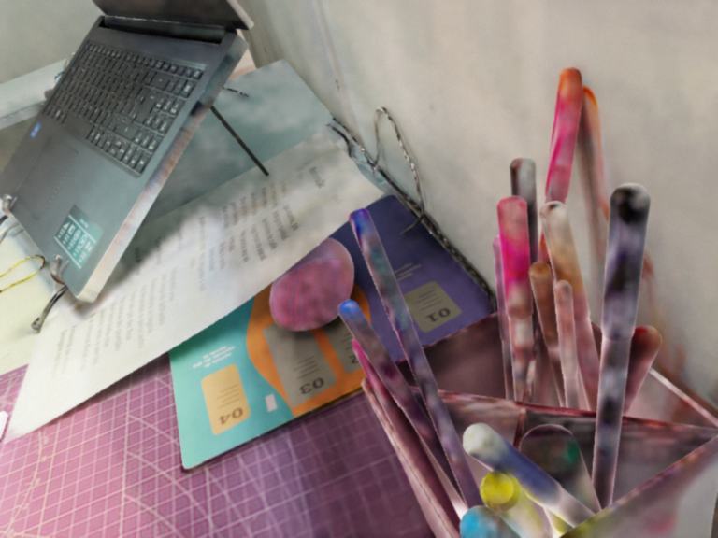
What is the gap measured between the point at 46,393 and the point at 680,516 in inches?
15.88

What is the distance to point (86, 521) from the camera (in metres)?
0.324

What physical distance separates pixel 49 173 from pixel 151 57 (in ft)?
0.558

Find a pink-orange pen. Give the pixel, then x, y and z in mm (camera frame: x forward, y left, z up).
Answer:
(572, 113), at (184, -68, 50)

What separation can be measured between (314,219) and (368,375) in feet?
0.727

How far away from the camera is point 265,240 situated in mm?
425

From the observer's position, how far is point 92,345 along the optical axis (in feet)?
1.437

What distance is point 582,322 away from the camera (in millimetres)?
191

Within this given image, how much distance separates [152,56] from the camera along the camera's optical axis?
55.9 centimetres

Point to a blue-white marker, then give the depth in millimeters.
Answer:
(534, 478), 142 millimeters

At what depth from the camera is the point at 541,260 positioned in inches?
8.28

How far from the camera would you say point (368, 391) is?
0.205 m

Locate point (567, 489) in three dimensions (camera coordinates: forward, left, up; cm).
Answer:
(16.8, -6.0, -6.4)

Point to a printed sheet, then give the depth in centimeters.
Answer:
(254, 247), 42.5 centimeters

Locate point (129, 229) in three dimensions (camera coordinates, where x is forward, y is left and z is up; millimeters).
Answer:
(463, 183, 32)

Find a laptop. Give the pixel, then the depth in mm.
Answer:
(86, 127), 591 mm

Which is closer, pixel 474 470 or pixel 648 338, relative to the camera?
pixel 648 338

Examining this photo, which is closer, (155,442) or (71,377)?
(155,442)

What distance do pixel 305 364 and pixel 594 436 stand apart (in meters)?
0.210

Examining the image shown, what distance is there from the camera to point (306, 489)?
0.299 m

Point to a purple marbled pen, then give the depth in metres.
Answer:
(365, 223), 0.186 metres

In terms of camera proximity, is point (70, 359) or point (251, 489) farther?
point (70, 359)
